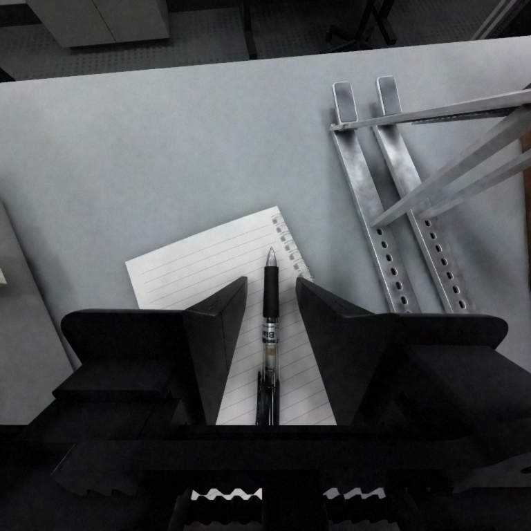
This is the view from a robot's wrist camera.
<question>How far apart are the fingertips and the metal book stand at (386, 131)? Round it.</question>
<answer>19 cm</answer>
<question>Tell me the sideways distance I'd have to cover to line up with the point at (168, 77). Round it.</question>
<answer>11 cm to the left</answer>
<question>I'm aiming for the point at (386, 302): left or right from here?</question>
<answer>Right</answer>
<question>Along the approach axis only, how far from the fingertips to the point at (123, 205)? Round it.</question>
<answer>6 cm</answer>
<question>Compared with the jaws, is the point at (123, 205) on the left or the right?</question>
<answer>Left</answer>
